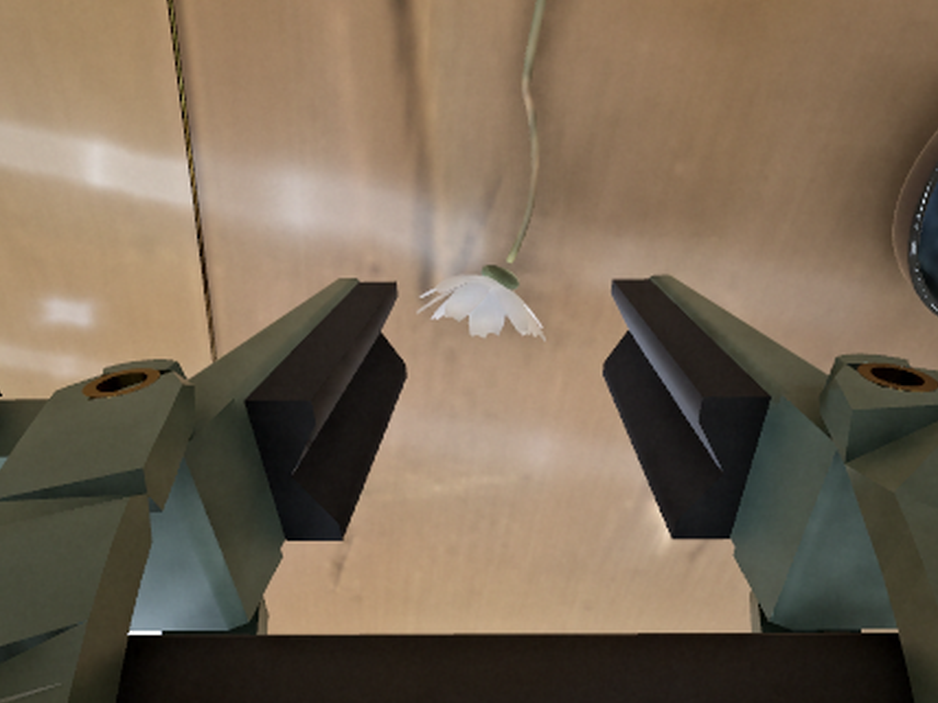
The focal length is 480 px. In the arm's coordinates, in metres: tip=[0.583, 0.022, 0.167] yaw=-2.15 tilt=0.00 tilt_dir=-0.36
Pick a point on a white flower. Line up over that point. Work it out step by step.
White flower: pixel (492, 287)
Where the gripper would land: (503, 241)
Offset right in the image ≈ -0.005 m
Offset up in the image ≈ -0.009 m
Image right, in the arm's axes = (cos(yaw), sin(yaw)) = (cos(-2.15), sin(-2.15)) = (-0.547, -0.837)
Image up, in the arm's axes = (-sin(yaw), cos(yaw)) = (0.837, -0.547)
Move = offset right · image right + offset up · image up = -0.005 · (-0.547, -0.837) + (-0.009) · (0.837, -0.547) = (-0.005, 0.009) m
New position = tip + move = (0.583, 0.022) + (-0.005, 0.009) = (0.578, 0.031) m
Distance to move = √((-0.005)² + 0.009²) = 0.010 m
Lined up before the move (within 0.02 m)? 0.010 < 0.02, so yes
